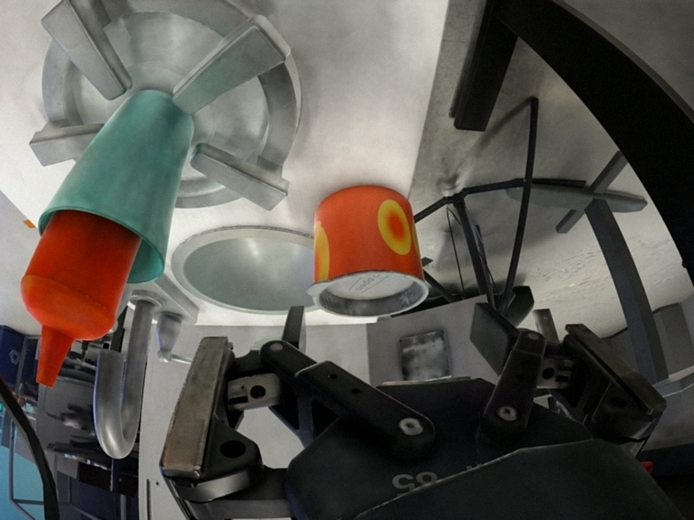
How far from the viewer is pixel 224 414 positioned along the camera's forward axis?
0.085 meters

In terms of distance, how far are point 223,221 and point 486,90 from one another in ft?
1.866

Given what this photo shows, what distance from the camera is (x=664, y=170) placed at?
177 mm

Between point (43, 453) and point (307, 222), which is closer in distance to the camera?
point (43, 453)

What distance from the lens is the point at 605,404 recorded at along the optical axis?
0.070 m

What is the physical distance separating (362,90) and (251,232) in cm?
12.4

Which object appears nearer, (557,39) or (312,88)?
(312,88)

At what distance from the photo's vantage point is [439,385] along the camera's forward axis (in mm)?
93

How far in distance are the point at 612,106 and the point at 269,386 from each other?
0.363 m

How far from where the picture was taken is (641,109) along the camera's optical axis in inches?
7.42

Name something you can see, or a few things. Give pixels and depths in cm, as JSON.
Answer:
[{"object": "tap spout", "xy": [117, 429], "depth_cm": 16.1}, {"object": "orange-red can", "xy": [353, 215], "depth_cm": 17.7}, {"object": "teal cup", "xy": [128, 167], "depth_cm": 8.5}, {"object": "faucet handle", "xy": [166, 330], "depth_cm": 30.4}]

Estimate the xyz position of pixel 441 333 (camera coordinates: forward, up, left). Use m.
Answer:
(0.554, -0.129, -0.165)

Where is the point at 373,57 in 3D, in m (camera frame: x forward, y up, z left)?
(0.118, 0.083, -0.011)

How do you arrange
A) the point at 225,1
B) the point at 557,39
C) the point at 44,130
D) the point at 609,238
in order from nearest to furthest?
the point at 225,1 → the point at 44,130 → the point at 557,39 → the point at 609,238

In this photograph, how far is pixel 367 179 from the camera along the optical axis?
0.183 meters

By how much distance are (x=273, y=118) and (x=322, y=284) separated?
0.084m

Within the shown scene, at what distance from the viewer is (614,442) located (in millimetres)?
65

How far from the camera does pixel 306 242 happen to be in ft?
0.757
